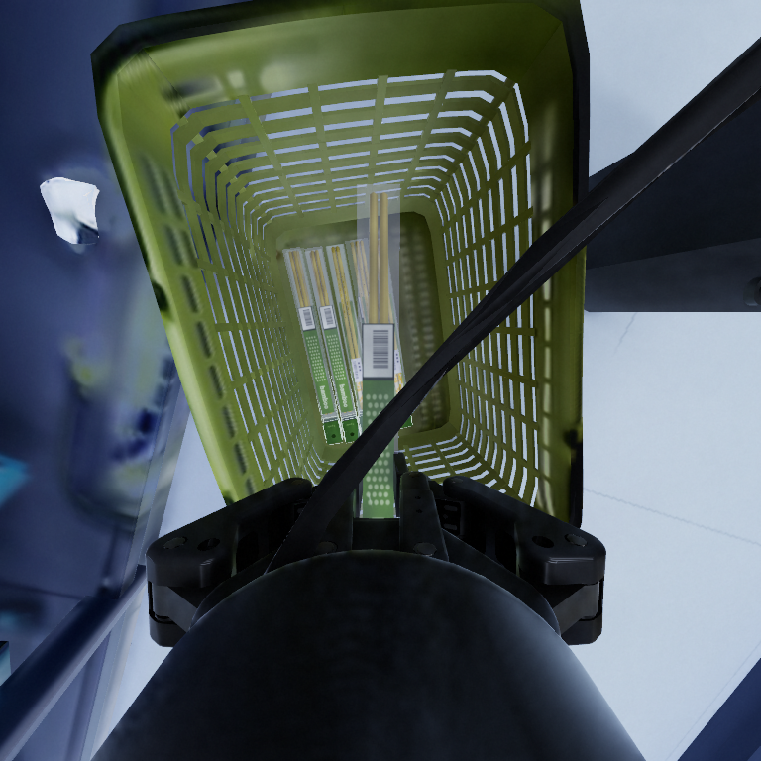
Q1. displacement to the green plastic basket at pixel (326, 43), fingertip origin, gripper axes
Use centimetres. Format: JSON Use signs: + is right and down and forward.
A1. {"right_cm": -3.1, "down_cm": -25.8, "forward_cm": 1.2}

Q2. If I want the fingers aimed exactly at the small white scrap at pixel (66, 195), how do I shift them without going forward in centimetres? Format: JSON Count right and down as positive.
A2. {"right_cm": -26.7, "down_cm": -20.8}

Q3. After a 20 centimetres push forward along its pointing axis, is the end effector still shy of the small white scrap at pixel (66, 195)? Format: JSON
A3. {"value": false}

